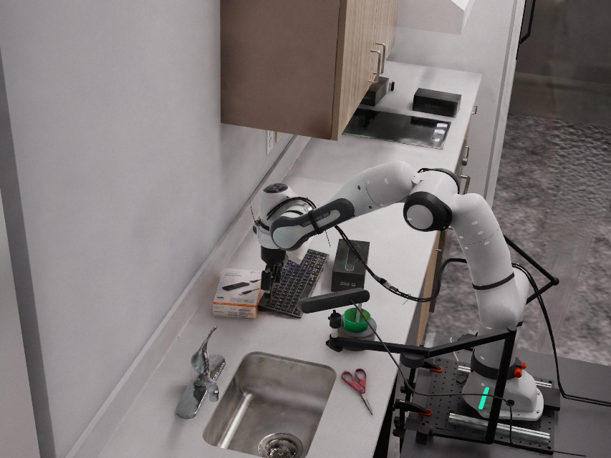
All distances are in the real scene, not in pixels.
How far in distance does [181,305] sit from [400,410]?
681 mm

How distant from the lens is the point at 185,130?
2.305 meters

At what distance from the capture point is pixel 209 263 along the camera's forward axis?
8.685 ft

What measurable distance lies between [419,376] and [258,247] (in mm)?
703

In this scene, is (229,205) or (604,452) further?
(229,205)

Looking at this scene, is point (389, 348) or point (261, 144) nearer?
point (389, 348)

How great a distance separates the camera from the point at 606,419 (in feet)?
8.077

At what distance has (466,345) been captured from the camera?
2.081m

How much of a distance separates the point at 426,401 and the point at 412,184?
655 millimetres

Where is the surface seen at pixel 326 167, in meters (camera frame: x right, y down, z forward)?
(0.085, -0.241, 3.455)

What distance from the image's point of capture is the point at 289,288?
2.685 meters

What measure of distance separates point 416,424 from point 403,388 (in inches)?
9.97

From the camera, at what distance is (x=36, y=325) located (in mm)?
1707

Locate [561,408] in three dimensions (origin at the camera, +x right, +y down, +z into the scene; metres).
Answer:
(0.731, 0.513, 2.493)

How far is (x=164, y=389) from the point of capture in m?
2.291

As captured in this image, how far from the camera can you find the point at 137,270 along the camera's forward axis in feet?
7.067

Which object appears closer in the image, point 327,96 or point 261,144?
point 327,96

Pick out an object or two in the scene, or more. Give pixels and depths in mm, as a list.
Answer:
- red scissors [355, 385]: 2324 mm
- faucet [191, 399]: 2237 mm
- long dark box [446, 101]: 3927 mm
